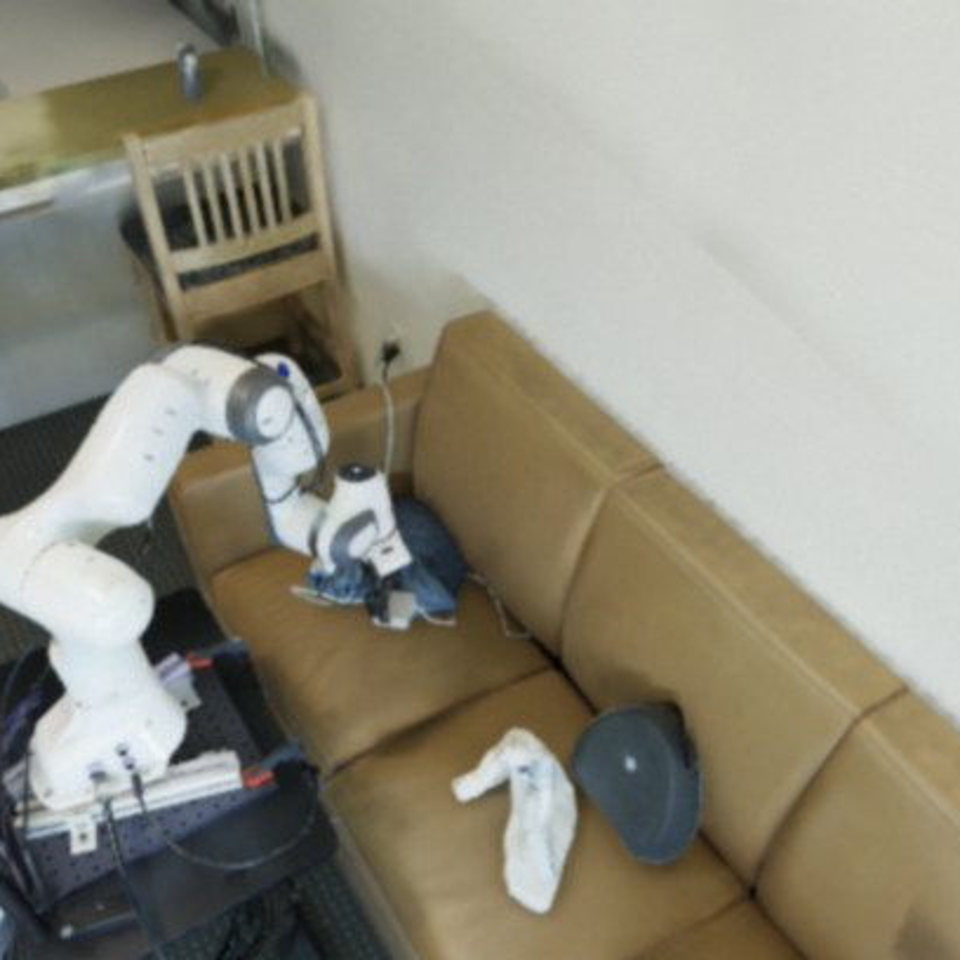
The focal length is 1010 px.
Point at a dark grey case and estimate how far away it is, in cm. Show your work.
Location: (652, 789)
Endpoints: (604, 713), (694, 832)
Span in the image = √((694 − 604)² + (832 − 713)²) = 149 px
True span ≈ 24.4 cm
Depth = focal length × true span / span in the image = 1010 × 24.4 / 149 = 165.4 cm
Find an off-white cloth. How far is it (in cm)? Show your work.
Location: (532, 897)
Endpoints: (492, 748), (559, 874)
Span in the image = √((559 − 492)² + (874 − 748)²) = 143 px
True span ≈ 24.5 cm
Depth = focal length × true span / span in the image = 1010 × 24.5 / 143 = 173.0 cm
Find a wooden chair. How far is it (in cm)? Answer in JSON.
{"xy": [248, 236], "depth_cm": 261.4}
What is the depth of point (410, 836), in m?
1.754
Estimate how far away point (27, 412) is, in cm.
324.4
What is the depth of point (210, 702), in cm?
160.3
